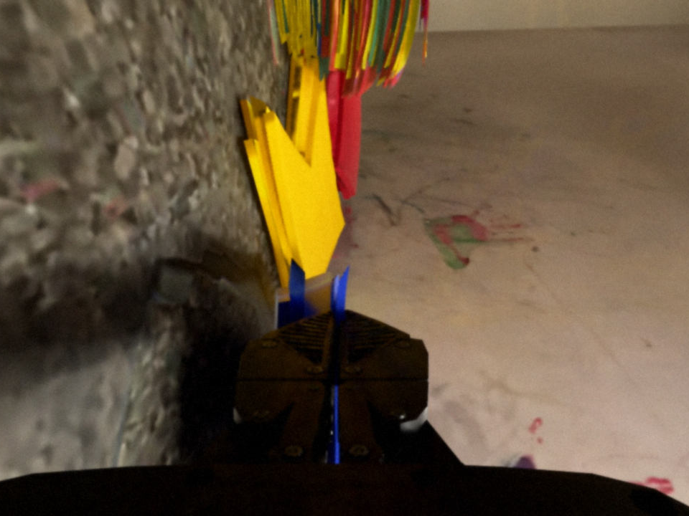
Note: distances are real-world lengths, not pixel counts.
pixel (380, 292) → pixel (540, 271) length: 20.9 cm
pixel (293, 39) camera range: 32.2 cm
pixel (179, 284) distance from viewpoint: 19.5 cm
